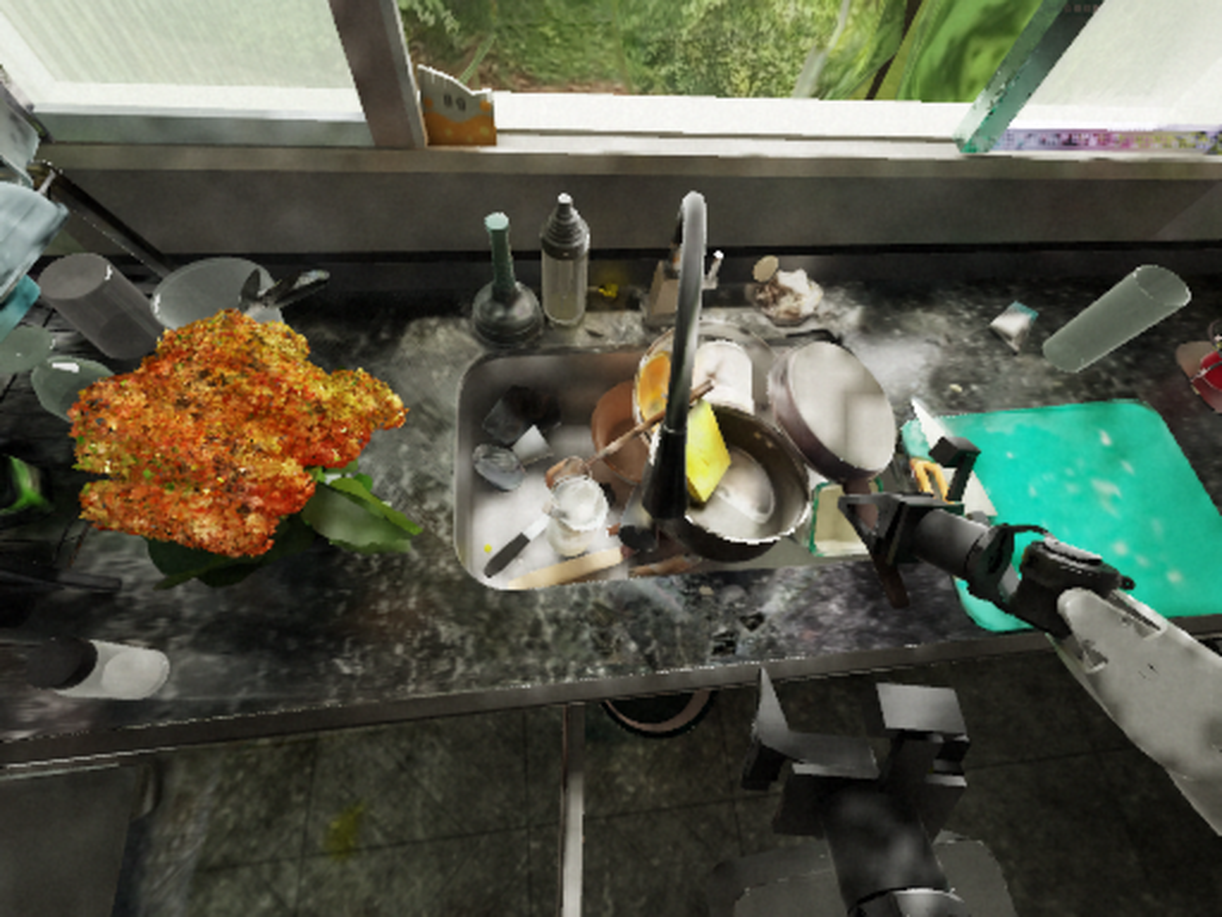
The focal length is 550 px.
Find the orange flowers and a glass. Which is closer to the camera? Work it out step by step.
Orange flowers: at (254, 505), depth ≈ 37.9 cm
Glass: at (1168, 292), depth ≈ 69.7 cm
Comparison: 37.9 < 69.7
Answer: orange flowers
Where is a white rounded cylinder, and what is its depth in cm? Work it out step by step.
Pixel: (137, 674)
Endpoints: (111, 696), (113, 645)
Apparent size = sqrt((113 - 111)^2 + (696 - 645)^2) = 51 px
Actual size ≈ 4.6 cm
Distance from the camera = focal length * actual size / apparent size = 550 * 4.6 / 51 = 49.6 cm
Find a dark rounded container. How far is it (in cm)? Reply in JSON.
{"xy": [495, 323], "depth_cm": 70.7}
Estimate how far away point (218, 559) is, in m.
0.457
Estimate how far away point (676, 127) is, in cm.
68.6
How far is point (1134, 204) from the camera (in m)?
0.786
